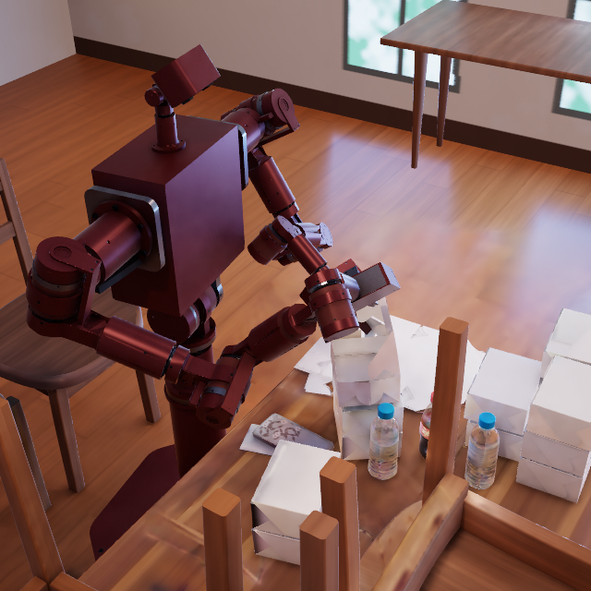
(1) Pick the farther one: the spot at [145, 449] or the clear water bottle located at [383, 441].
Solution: The spot at [145, 449] lies farther out.
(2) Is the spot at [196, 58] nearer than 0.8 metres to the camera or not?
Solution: No.
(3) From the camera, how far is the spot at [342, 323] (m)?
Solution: Around 1.35 metres.
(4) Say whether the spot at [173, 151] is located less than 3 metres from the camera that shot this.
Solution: Yes.
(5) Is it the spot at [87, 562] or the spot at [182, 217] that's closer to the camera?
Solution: It's the spot at [182, 217].
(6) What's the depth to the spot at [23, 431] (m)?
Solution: The camera is 2.51 metres from the spot at [23, 431].
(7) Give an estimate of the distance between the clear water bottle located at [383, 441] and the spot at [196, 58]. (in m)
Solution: My estimate is 0.80 metres.
